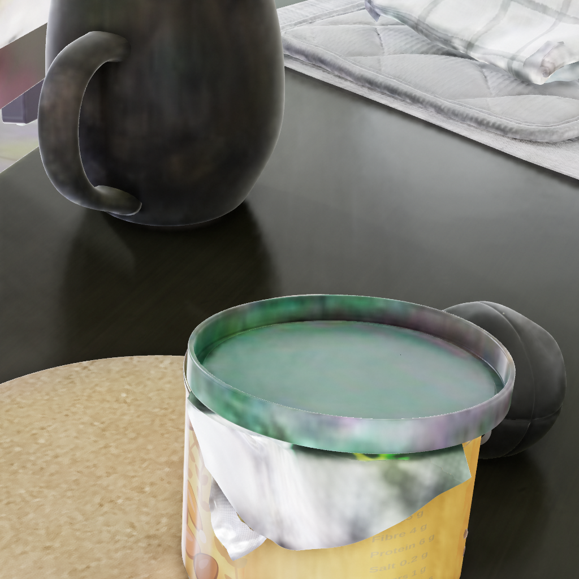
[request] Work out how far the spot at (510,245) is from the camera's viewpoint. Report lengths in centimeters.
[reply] roughly 61.6 cm
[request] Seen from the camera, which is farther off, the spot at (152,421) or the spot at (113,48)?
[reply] the spot at (113,48)
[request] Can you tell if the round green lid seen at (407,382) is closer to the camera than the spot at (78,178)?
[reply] yep
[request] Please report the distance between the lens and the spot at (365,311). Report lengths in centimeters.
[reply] roughly 41.5 cm
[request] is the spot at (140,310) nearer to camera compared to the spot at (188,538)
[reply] nope
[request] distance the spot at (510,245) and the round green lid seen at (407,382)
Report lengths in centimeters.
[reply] roughly 25.4 cm
